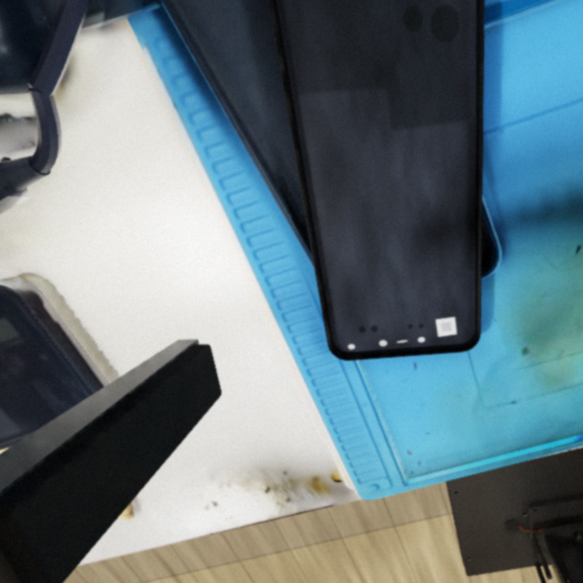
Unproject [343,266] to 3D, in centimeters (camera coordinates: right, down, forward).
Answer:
(3.0, -1.0, 18.3)

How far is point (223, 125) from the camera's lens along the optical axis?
0.193 metres

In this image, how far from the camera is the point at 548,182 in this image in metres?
0.158

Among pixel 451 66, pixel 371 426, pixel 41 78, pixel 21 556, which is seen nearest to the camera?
pixel 21 556

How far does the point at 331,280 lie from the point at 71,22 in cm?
12.9

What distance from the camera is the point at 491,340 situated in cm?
18.3

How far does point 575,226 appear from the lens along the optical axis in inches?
6.22

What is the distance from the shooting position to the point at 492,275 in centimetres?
17.5

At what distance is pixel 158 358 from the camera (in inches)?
3.26

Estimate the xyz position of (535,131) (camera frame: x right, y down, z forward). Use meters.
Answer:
(0.110, -0.070, 0.156)

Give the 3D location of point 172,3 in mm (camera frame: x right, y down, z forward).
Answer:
(-33, -101, 179)

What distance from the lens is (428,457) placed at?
0.691ft

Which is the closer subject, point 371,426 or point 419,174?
point 419,174

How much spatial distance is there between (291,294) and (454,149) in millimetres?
101

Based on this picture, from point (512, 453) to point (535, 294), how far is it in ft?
0.330

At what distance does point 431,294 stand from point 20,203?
0.191m

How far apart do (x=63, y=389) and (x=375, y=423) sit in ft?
0.550

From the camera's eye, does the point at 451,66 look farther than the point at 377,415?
No

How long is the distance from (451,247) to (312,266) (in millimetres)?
65

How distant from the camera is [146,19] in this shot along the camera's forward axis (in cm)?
19.2

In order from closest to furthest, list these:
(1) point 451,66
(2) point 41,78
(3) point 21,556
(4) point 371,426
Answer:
(3) point 21,556 → (1) point 451,66 → (2) point 41,78 → (4) point 371,426

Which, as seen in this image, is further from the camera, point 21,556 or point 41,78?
point 41,78

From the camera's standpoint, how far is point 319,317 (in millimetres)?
203
